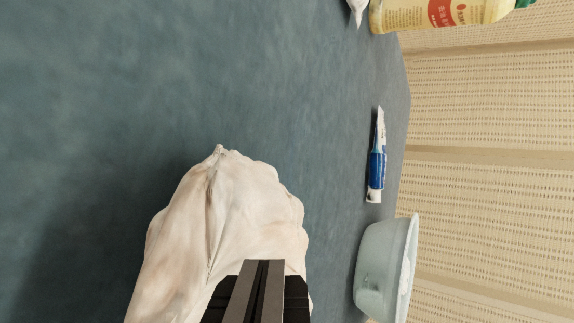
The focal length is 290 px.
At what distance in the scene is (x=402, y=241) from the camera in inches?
21.65

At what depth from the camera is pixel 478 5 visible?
0.41 m

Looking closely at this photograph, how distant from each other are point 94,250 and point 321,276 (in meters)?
0.34

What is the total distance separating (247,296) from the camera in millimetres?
79

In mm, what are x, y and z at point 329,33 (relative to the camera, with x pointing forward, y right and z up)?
(366, 54, 159)

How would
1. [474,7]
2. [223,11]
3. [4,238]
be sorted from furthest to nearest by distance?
1. [474,7]
2. [223,11]
3. [4,238]

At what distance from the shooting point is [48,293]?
0.440 feet

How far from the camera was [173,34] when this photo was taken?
17.5 centimetres

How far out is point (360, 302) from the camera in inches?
22.81

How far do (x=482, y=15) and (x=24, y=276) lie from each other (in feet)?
1.83

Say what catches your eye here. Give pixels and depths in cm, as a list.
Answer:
- yellow bottle [488,4]: 40.8 cm
- pale blue basin [372,259]: 56.3 cm

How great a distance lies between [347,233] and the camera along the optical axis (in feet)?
1.71

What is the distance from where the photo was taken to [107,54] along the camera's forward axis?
0.14 metres

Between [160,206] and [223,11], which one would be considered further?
[223,11]

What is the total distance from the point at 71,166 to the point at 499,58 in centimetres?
163.4

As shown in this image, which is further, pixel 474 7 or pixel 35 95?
pixel 474 7

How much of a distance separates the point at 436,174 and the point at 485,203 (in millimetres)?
212

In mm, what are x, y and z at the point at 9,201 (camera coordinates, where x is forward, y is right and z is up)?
(119, -108, -15)
